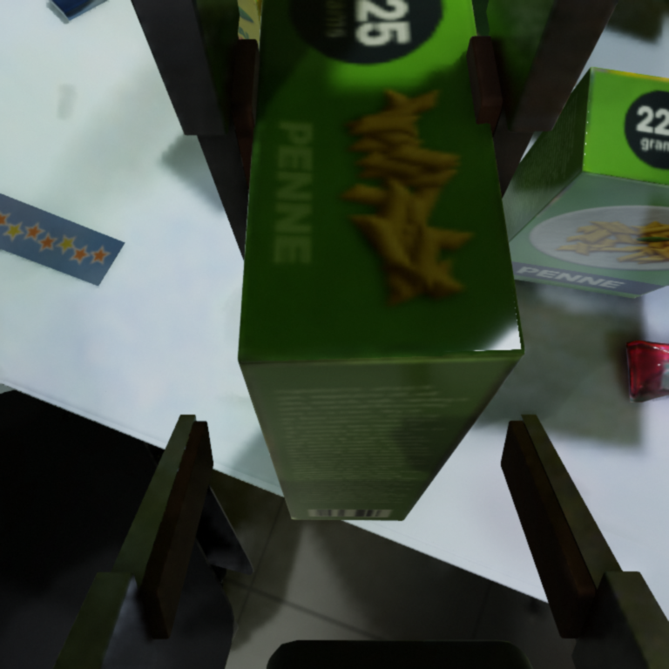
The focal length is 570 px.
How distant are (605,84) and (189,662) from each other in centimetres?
76.1

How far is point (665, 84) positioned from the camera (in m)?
0.200

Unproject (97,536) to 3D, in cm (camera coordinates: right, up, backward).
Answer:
(-30.3, -25.9, -72.7)

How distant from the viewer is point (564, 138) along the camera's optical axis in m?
0.217

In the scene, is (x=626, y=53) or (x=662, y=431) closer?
(x=662, y=431)

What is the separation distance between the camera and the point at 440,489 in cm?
32.2

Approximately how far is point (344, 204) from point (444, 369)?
0.090ft

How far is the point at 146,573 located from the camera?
0.333ft

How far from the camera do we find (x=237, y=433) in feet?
1.073

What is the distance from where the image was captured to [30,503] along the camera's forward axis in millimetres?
732

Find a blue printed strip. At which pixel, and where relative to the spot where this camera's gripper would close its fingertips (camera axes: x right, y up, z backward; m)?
(64, 237), offset (-0.168, 0.085, -0.199)

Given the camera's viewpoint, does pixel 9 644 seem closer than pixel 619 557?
No

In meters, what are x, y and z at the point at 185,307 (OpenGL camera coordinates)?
(-0.088, 0.016, -0.337)

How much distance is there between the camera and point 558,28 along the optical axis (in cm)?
6.5

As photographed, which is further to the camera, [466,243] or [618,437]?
[618,437]

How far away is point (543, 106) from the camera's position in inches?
2.96

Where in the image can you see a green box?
[355,127]

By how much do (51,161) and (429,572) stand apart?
92.7 centimetres

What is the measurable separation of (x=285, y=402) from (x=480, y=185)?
0.042 meters
